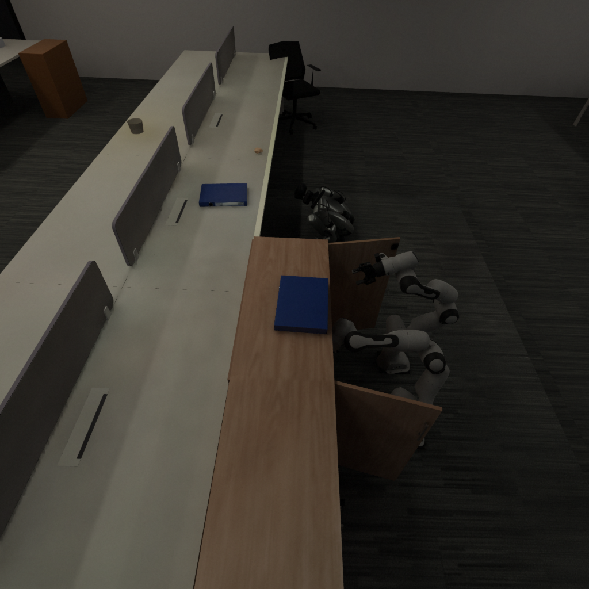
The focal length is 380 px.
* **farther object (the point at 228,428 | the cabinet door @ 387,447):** the cabinet door @ 387,447
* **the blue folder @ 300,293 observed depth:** 1.8 m
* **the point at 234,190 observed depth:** 2.6 m
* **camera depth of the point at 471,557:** 1.9 m
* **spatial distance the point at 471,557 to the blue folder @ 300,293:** 1.5 m
